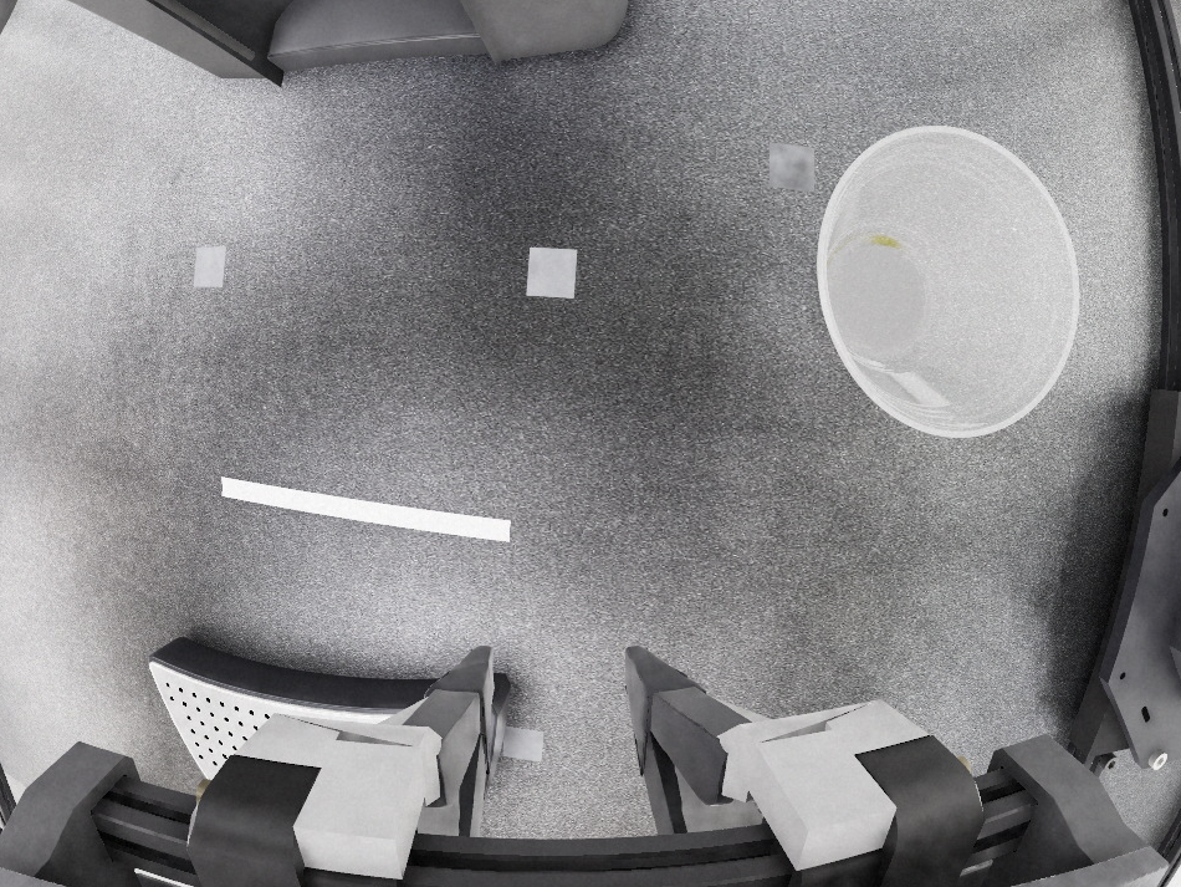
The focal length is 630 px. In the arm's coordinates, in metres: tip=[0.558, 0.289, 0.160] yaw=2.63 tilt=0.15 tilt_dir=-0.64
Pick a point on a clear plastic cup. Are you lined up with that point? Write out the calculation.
Clear plastic cup: pixel (987, 294)
Spot straight below the gripper: (595, 544)
Error right in the image: about 0.153 m
Error up in the image: about 0.105 m
Image right, in the arm's axes = (cos(yaw), sin(yaw)) = (cos(2.63), sin(2.63)) = (-0.872, 0.490)
Image up, in the arm's axes = (-sin(yaw), cos(yaw)) = (-0.490, -0.872)
Move = error right * image right + error up * image up = 0.153 * (-0.872, 0.490) + 0.105 * (-0.490, -0.872) = (-0.185, -0.017) m
Target = tip + move = (0.558, 0.289) + (-0.185, -0.017) = (0.373, 0.272) m
Length of the move = sqrt((-0.185)^2 + (-0.017)^2) = 0.186 m
Lined up (within 0.02 m)? 0.186 >= 0.02, so no
